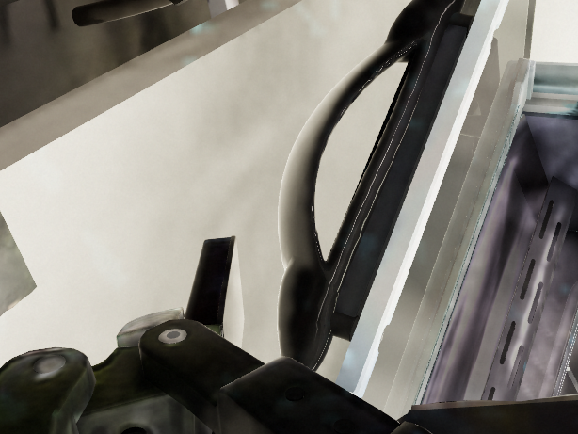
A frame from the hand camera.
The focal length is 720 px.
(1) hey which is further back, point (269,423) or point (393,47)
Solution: point (393,47)
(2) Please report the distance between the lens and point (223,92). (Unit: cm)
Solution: 23.9
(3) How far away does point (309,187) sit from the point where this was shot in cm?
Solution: 20.2
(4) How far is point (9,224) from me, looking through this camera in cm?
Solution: 18.1
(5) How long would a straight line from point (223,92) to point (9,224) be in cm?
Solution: 8.7
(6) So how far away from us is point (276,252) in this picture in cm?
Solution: 28.1
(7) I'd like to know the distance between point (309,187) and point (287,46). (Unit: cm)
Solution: 8.3
